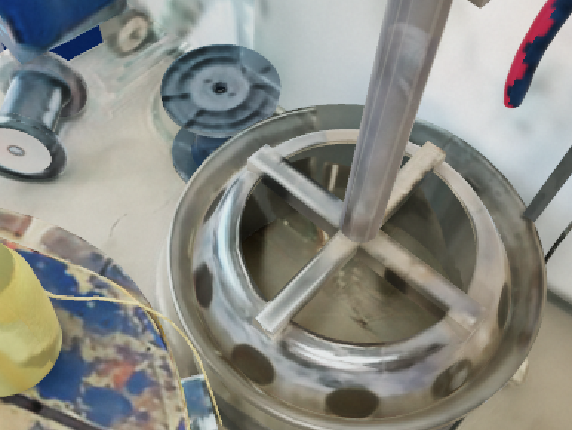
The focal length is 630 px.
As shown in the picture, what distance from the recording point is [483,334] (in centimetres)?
99.7

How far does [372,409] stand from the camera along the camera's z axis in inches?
37.77

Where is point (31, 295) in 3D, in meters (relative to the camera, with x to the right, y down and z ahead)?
(-0.149, 0.047, 0.357)

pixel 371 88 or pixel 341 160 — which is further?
pixel 341 160

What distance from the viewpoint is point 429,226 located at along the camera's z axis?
1364mm

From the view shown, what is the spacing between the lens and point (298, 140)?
1153mm

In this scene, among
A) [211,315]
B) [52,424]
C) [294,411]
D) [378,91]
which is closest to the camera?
[52,424]

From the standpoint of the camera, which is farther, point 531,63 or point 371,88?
point 371,88

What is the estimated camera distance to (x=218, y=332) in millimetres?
1016

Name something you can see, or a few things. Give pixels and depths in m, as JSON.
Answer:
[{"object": "dark grey spool", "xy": [58, 85], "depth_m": 1.458}, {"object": "wheel rim machine stand", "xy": [326, 412], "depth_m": 0.966}]

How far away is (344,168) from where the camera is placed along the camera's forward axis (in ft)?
4.404

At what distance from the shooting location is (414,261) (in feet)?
3.246

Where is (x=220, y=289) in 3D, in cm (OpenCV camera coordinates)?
(-10.7, 12.1, 100.6)

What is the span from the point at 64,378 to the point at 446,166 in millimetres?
859

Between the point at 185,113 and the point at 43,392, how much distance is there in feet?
3.129

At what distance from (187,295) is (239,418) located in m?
0.302

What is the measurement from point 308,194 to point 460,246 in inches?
16.20

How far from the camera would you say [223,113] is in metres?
1.310
